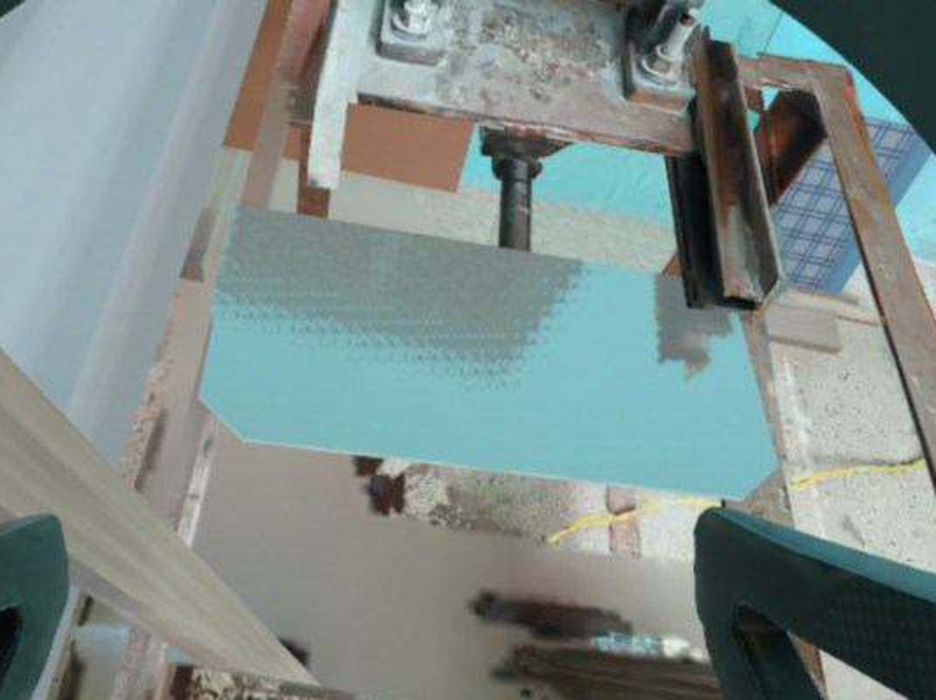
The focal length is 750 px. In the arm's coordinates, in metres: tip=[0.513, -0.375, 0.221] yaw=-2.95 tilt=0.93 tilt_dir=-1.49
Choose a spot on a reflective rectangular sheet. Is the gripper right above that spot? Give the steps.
Reflective rectangular sheet: at (431, 364)
Going straight down, the gripper lands: below the image
Error right in the image ≈ 0.068 m
Error up in the image ≈ 0.216 m
Image right, in the arm's axes = (cos(yaw), sin(yaw)) = (cos(-2.95), sin(-2.95)) = (-0.982, -0.190)
Image up, in the arm's axes = (-sin(yaw), cos(yaw)) = (0.190, -0.982)
Move = error right × image right + error up × image up = 0.068 × (-0.982, -0.190) + 0.216 × (0.190, -0.982) = (-0.026, -0.225) m
Target = tip + move = (0.513, -0.375) + (-0.026, -0.225) = (0.487, -0.600) m
Distance to move = √((-0.026)² + (-0.225)²) = 0.226 m
Lined up (within 0.02 m)? 0.226 ≥ 0.02, so no
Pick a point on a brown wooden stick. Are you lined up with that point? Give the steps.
Brown wooden stick: at (28, 467)
Going straight down, the gripper lands: below the image
Error right in the image ≈ -0.087 m
Error up in the image ≈ 0.051 m
Image right, in the arm's axes = (cos(yaw), sin(yaw)) = (cos(-2.95), sin(-2.95)) = (-0.982, -0.190)
Image up, in the arm's axes = (-sin(yaw), cos(yaw)) = (0.190, -0.982)
Move = error right × image right + error up × image up = -0.087 × (-0.982, -0.190) + 0.051 × (0.190, -0.982) = (0.095, -0.034) m
Target = tip + move = (0.513, -0.375) + (0.095, -0.034) = (0.608, -0.409) m
Distance to move = √(0.095² + (-0.034)²) = 0.101 m
Lined up (within 0.02 m)? 0.101 ≥ 0.02, so no
